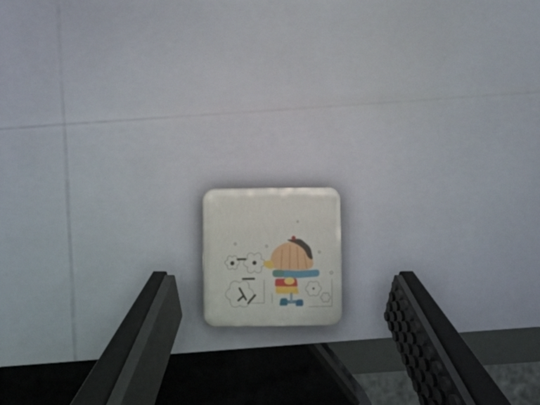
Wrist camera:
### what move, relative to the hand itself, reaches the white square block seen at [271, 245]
Left by 4 mm; up by 6 mm; forward by 9 mm.

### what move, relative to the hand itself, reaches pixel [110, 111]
Left by 73 mm; up by 53 mm; forward by 42 mm.

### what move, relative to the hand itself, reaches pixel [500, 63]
Right by 96 mm; up by 71 mm; forward by 53 mm.

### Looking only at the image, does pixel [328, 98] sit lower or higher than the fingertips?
Higher.

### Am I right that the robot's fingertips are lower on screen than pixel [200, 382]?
No.

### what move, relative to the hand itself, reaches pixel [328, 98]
Right by 21 mm; up by 58 mm; forward by 45 mm.

